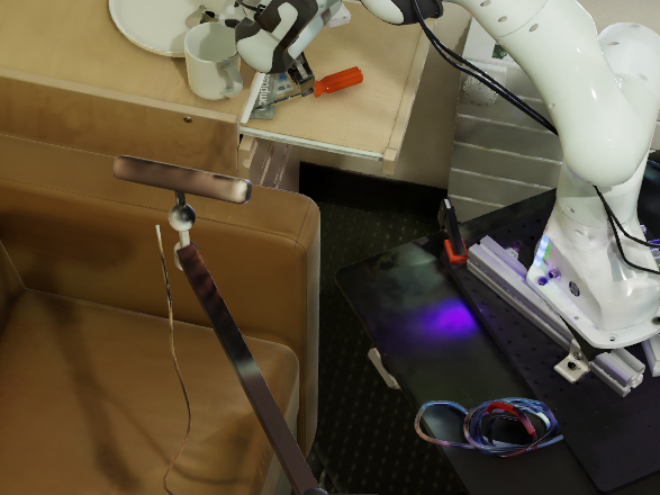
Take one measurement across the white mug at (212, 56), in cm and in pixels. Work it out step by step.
True span ≈ 12.4 cm
Edge pixels: (208, 22), (218, 98)
Span in the image = √((218 − 208)² + (98 − 22)²) = 77 px
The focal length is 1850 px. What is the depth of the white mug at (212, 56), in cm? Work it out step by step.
Distance = focal length × true span ÷ span in the image = 1850 × 12.4 ÷ 77 = 297.9 cm
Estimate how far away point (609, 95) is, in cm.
234.4
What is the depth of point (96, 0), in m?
3.173
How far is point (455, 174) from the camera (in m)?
3.455
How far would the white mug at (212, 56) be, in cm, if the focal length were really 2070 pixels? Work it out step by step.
Distance = focal length × true span ÷ span in the image = 2070 × 12.4 ÷ 77 = 333.4 cm
